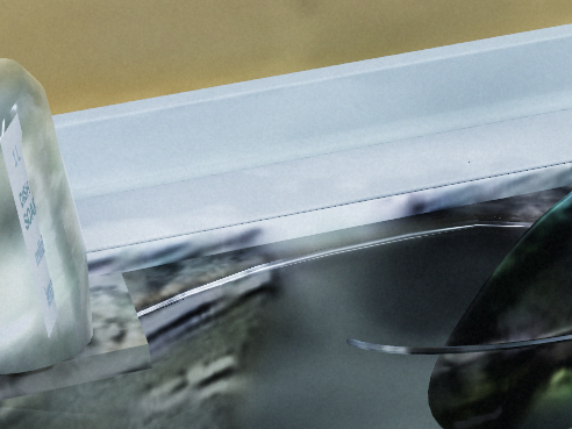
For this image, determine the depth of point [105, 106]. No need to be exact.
82 cm
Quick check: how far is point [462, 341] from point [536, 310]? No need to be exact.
4 cm
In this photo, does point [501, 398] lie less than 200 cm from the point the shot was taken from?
Yes
